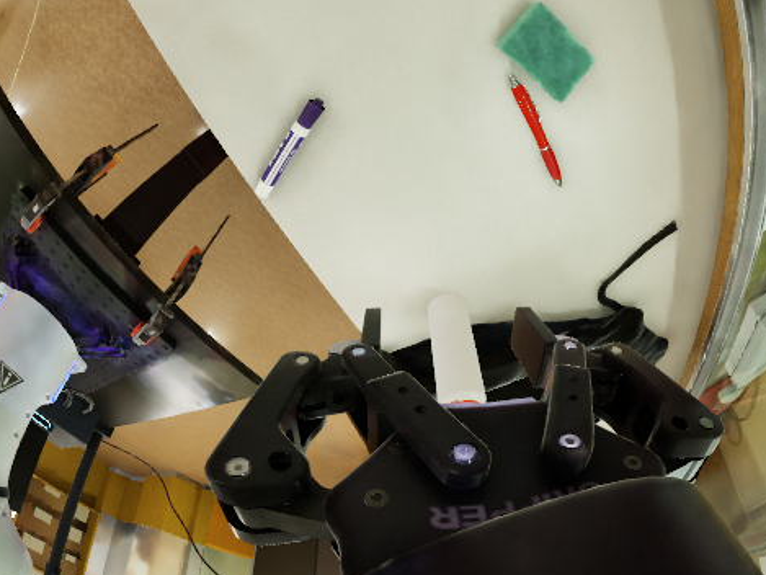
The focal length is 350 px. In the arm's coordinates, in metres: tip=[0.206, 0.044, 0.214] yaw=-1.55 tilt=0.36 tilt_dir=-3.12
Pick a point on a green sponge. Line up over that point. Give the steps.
Green sponge: pixel (528, 36)
Going straight down, the gripper lands at: (414, 156)
Gap right in the image ≈ 0.096 m
Gap up in the image ≈ 0.132 m
Image right, in the arm's axes = (cos(yaw), sin(yaw)) = (cos(-1.55), sin(-1.55)) = (0.021, -1.000)
Image up, in the arm's axes = (-sin(yaw), cos(yaw)) = (1.000, 0.021)
Move = gap right × image right + gap up × image up = 0.096 × (0.021, -1.000) + 0.132 × (1.000, 0.021) = (0.134, -0.093) m
New position = tip + move = (0.206, 0.044) + (0.134, -0.093) = (0.340, -0.049) m
Length of the move = √(0.134² + (-0.093)²) = 0.163 m
Lined up to begin with (within 0.02 m)? 0.163 ≥ 0.02, so no
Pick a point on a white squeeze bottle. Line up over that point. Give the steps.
White squeeze bottle: pixel (454, 361)
Going straight down, the gripper lands at: (414, 156)
Gap right in the image ≈ 0.046 m
Gap up in the image ≈ -0.182 m
Image right, in the arm's axes = (cos(yaw), sin(yaw)) = (cos(-1.55), sin(-1.55)) = (0.021, -1.000)
Image up, in the arm's axes = (-sin(yaw), cos(yaw)) = (1.000, 0.021)
Move = gap right × image right + gap up × image up = 0.046 × (0.021, -1.000) + (-0.182) × (1.000, 0.021) = (-0.181, -0.050) m
New position = tip + move = (0.206, 0.044) + (-0.181, -0.050) = (0.025, -0.006) m
Length of the move = √((-0.181)² + (-0.050)²) = 0.188 m
Lined up to begin with (within 0.02 m)? 0.188 ≥ 0.02, so no
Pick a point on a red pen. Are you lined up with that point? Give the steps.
Red pen: pixel (516, 89)
Going straight down, the gripper lands at: (414, 156)
Gap right in the image ≈ 0.093 m
Gap up in the image ≈ 0.080 m
Image right, in the arm's axes = (cos(yaw), sin(yaw)) = (cos(-1.55), sin(-1.55)) = (0.021, -1.000)
Image up, in the arm's axes = (-sin(yaw), cos(yaw)) = (1.000, 0.021)
Move = gap right × image right + gap up × image up = 0.093 × (0.021, -1.000) + 0.080 × (1.000, 0.021) = (0.082, -0.091) m
New position = tip + move = (0.206, 0.044) + (0.082, -0.091) = (0.288, -0.047) m
Length of the move = √(0.082² + (-0.091)²) = 0.122 m
Lined up (within 0.02 m)? 0.122 ≥ 0.02, so no
